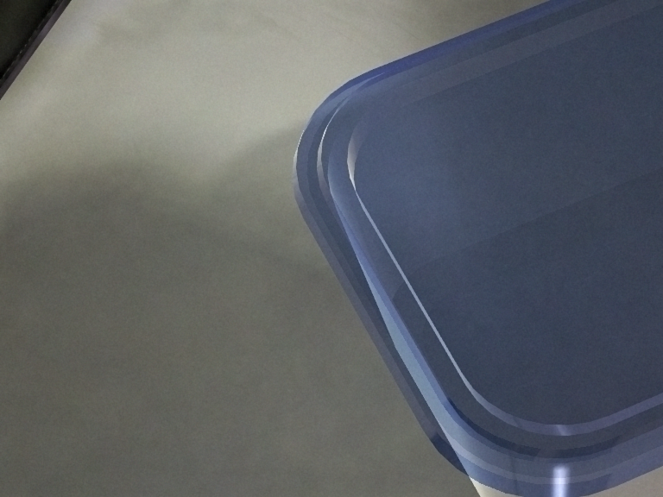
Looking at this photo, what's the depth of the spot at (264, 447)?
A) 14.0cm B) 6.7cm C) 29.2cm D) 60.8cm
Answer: D
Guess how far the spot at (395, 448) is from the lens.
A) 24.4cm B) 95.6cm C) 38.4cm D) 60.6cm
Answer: D
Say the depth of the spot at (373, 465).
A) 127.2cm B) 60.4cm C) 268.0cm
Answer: B
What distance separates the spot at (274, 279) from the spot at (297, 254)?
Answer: 0.9cm.
